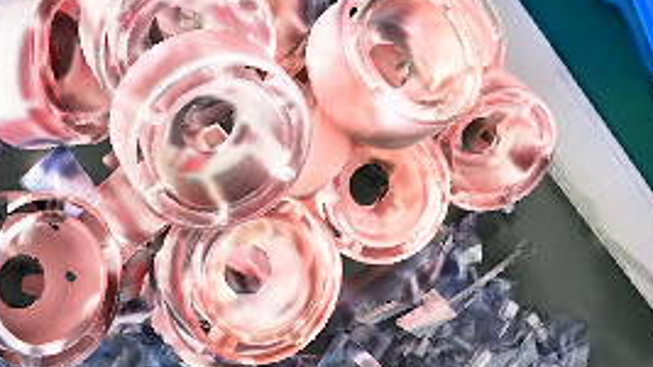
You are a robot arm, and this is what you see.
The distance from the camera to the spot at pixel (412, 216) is 36.1cm.
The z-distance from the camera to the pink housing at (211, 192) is 28.1cm.
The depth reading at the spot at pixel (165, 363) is 33.9cm.
